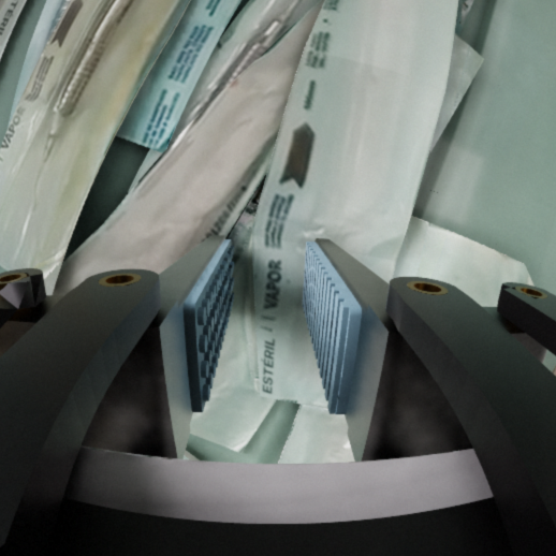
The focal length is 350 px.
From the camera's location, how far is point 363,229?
0.11 m

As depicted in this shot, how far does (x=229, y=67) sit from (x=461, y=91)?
0.08 m

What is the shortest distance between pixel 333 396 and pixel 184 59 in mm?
103

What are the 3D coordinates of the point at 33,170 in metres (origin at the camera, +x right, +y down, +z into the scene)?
(-0.084, -0.039, 0.098)

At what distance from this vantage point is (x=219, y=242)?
0.331 ft

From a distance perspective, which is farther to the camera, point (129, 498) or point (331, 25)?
point (331, 25)

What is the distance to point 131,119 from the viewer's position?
9.9cm

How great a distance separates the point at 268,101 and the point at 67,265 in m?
0.09

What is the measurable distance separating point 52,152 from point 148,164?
0.04 m

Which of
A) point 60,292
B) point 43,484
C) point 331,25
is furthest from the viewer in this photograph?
point 60,292

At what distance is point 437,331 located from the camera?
3.2 cm

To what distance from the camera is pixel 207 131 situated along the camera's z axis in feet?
0.32

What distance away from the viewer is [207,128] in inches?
3.87

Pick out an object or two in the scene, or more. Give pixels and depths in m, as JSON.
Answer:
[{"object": "blue pouch", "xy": [211, 16], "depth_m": 0.089}, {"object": "yellowed pouch", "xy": [22, 235], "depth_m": 0.103}]

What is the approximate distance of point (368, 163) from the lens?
10.2 cm

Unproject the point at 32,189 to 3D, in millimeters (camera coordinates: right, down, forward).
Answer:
(-85, -32, 100)

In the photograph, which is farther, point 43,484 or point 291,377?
point 291,377

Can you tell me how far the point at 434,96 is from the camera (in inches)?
3.62
